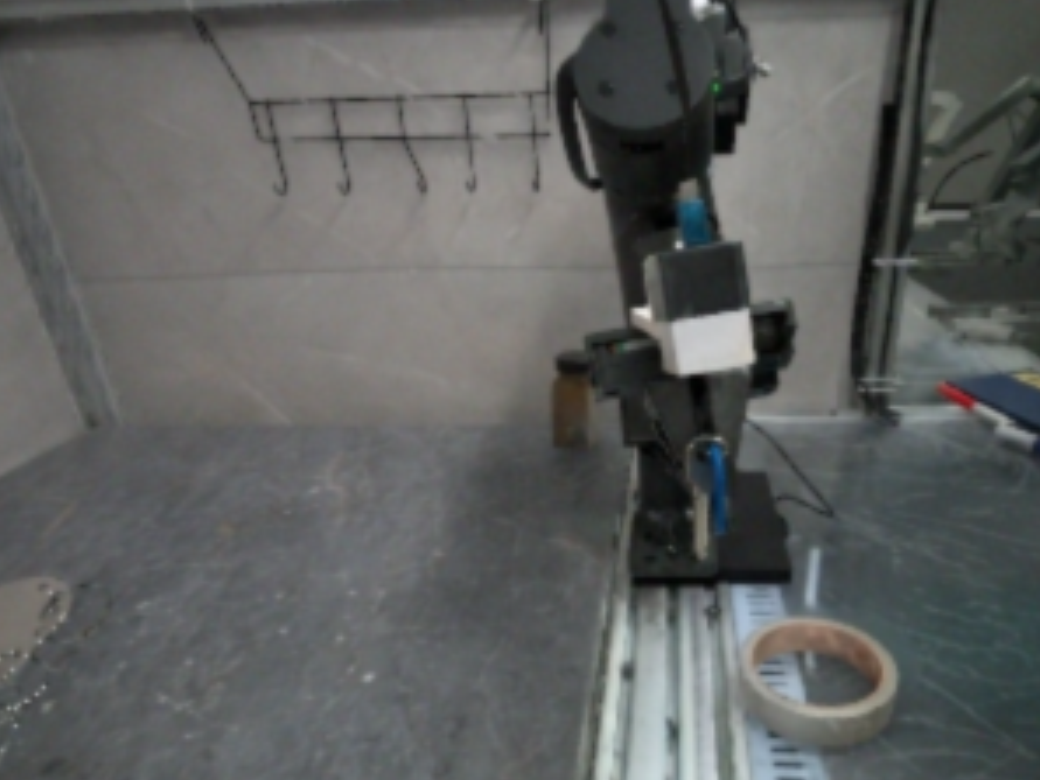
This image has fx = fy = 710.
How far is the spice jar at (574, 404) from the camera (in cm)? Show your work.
Actual size ≈ 11.3 cm
Edge pixels: (574, 349), (574, 451)
Apparent size = 451 - 349 = 102 px
Distance = focal length * actual size / apparent size = 710 * 11.3 / 102 = 78.7 cm
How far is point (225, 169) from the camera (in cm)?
83.8
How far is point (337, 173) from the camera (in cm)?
83.2
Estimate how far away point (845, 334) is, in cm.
88.3
